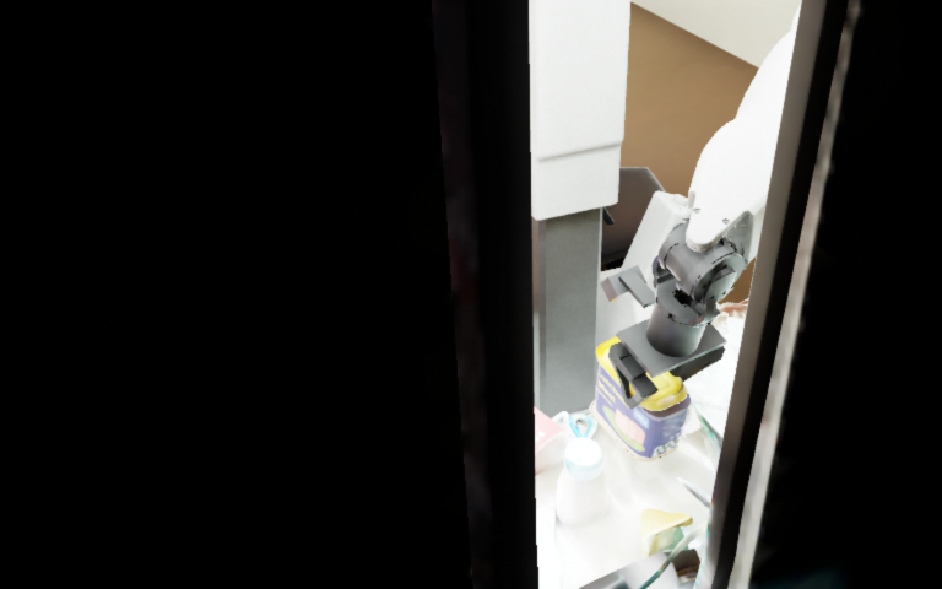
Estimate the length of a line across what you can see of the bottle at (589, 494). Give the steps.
Real span ≈ 6.0 cm
Endpoints: (556, 497), (608, 493)
Span in pixels = √((608 - 556)² + (497 - 493)²) = 52 px
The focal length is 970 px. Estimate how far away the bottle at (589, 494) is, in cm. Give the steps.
Distance from the camera = focal length × real span / span in pixels = 970 × 6.0 / 52 = 111.9 cm
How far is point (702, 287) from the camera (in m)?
0.941
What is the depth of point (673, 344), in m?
1.019
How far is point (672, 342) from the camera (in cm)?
101.8
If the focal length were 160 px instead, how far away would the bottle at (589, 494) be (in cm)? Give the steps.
Distance from the camera = focal length × real span / span in pixels = 160 × 6.0 / 52 = 18.5 cm
